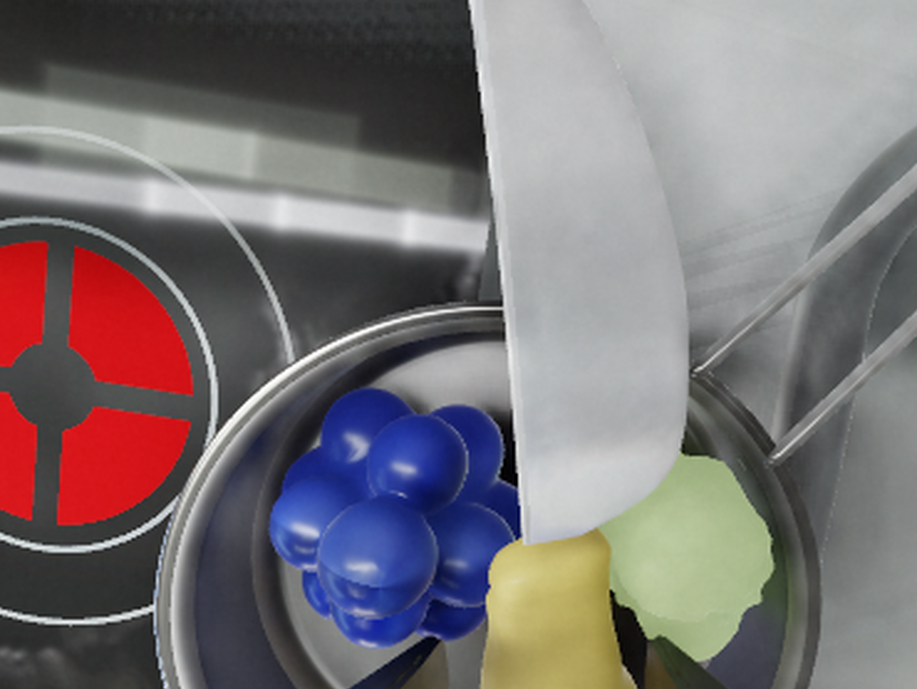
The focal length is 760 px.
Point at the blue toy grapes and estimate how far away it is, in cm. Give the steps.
Location: (410, 521)
Opposite edges: (346, 636), (447, 406)
Size in the image = sqrt((447 - 346)^2 + (636 - 406)^2) = 251 px
True size: about 3.8 cm
Distance from the camera = focal length * true size / size in the image = 760 * 3.8 / 251 = 11.5 cm
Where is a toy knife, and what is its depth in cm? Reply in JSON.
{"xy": [563, 85], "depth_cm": 8.1}
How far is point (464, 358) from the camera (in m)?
0.134
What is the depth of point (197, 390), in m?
0.137
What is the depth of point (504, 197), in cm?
8.4
